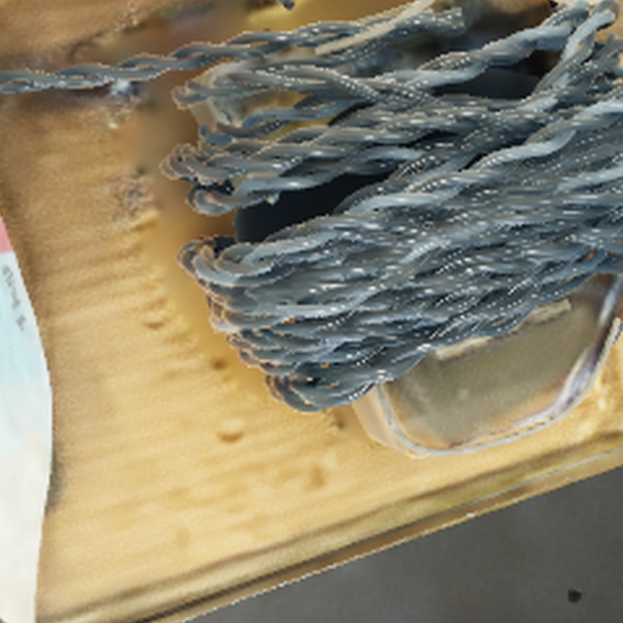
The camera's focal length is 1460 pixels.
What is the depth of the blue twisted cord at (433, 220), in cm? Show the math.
Physical size ≈ 8.6 cm
Endpoints: (379, 37), (469, 338)
Apparent size = √((469 - 379)² + (338 - 37)²) = 314 px
Depth = focal length · physical size / apparent size = 1460 · 8.6 / 314 = 40.0 cm
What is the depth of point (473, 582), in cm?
117.3
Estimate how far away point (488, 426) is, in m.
0.429
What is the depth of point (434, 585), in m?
1.163
